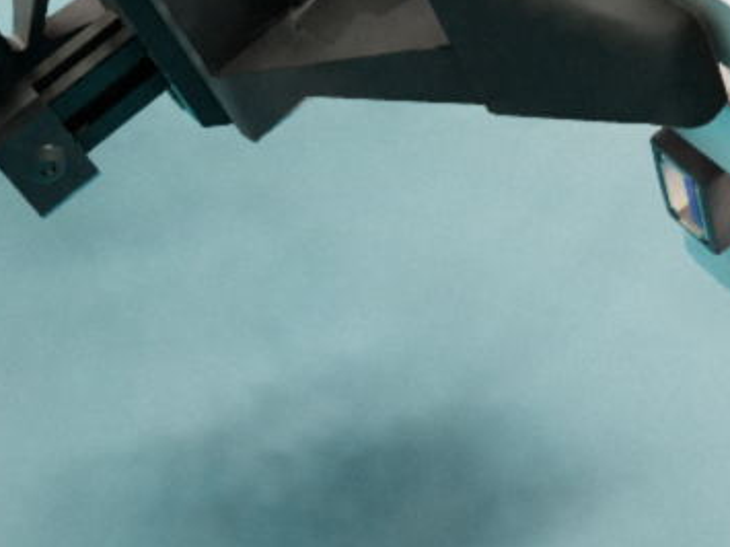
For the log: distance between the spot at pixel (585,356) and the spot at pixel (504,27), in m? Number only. 0.100
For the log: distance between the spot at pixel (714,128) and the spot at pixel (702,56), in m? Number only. 0.018
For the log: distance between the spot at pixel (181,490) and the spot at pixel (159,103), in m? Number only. 0.110
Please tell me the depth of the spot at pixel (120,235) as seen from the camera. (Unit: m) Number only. 0.278
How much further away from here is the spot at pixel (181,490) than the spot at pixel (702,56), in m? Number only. 0.082
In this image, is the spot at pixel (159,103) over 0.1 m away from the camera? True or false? True.
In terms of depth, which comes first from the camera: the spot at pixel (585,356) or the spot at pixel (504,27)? spot at pixel (504,27)
